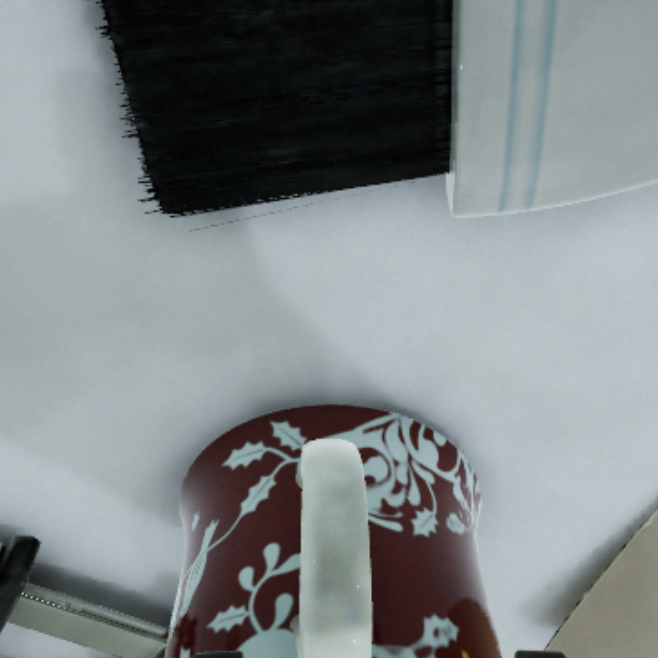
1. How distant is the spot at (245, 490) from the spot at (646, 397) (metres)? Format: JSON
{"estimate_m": 0.113}
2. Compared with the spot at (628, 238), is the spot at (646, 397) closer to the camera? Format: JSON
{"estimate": false}
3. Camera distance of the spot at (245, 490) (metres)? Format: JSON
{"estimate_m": 0.219}
